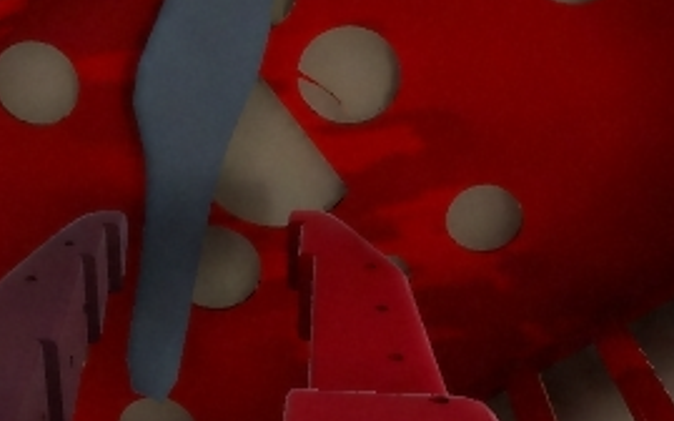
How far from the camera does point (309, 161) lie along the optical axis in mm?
159

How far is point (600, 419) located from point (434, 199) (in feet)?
0.171

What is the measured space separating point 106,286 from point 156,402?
46 mm

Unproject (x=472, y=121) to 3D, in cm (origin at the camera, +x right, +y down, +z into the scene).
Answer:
(2.1, -1.4, 15.5)

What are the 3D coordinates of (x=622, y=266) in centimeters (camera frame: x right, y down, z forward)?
(4.6, 0.9, 16.5)

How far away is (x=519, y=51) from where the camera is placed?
0.151 metres

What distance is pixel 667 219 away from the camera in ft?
0.533

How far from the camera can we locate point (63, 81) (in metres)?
0.153

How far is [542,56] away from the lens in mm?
151

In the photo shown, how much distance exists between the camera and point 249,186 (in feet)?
0.527

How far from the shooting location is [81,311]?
0.124m

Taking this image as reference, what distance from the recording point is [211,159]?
153mm

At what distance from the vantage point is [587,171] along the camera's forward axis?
0.521 ft

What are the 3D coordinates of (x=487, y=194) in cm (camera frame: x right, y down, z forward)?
(2.4, -0.3, 16.2)
